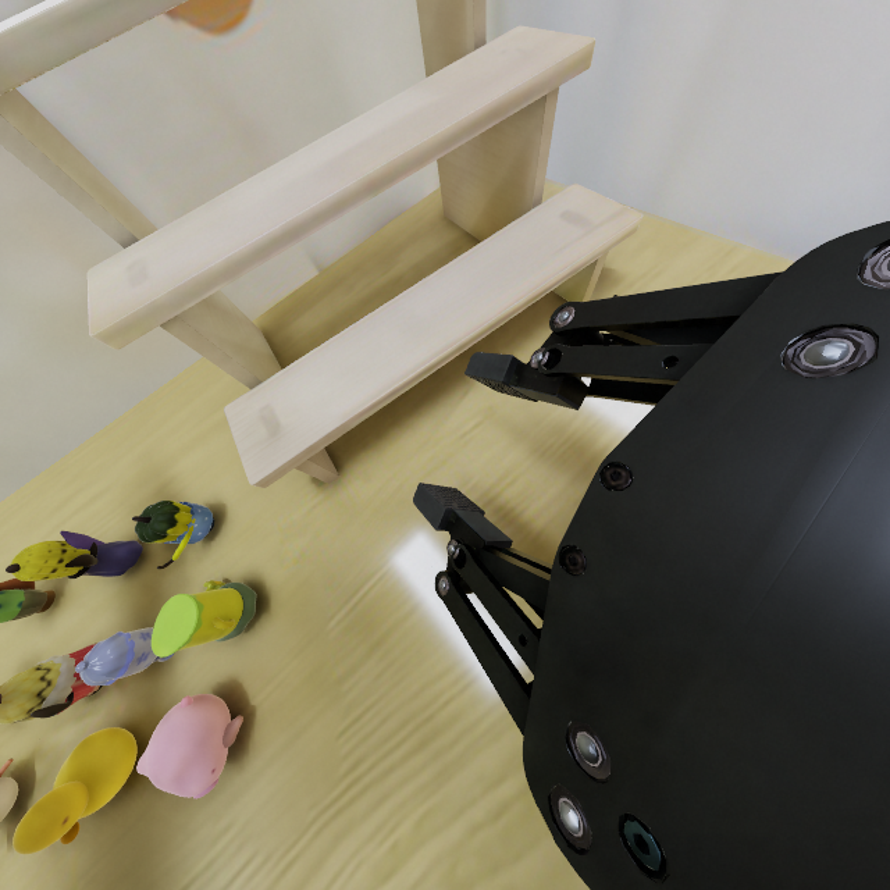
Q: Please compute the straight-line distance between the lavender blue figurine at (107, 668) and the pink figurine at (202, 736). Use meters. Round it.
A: Approximately 0.06 metres.
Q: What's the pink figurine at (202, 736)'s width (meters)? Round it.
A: Approximately 0.04 metres.
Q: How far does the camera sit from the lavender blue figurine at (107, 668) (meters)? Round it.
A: Approximately 0.14 metres.
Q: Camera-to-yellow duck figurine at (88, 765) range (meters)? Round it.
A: Approximately 0.14 metres.
